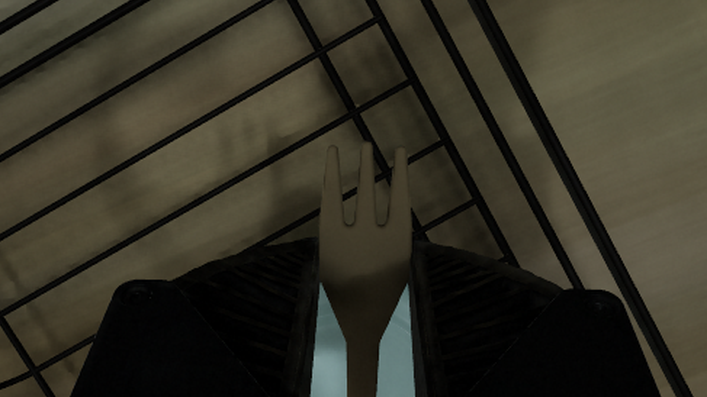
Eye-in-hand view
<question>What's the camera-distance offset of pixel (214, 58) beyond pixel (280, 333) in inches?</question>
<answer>Roughly 5.5 inches farther from the camera.</answer>
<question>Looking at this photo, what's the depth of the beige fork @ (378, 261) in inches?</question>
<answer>7.7 inches.</answer>
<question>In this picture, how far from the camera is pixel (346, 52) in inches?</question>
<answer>Approximately 11.8 inches.</answer>
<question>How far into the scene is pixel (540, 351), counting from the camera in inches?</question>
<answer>It's about 5.5 inches away.</answer>
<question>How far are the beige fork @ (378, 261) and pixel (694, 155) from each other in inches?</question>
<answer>Best guess: 7.1 inches.</answer>
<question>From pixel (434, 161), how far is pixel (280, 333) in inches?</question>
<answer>About 6.4 inches.</answer>
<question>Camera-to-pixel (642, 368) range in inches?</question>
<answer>Pixel (642, 368) sits about 5.4 inches away.</answer>
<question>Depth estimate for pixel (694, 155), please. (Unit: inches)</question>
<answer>About 12.1 inches from the camera.</answer>
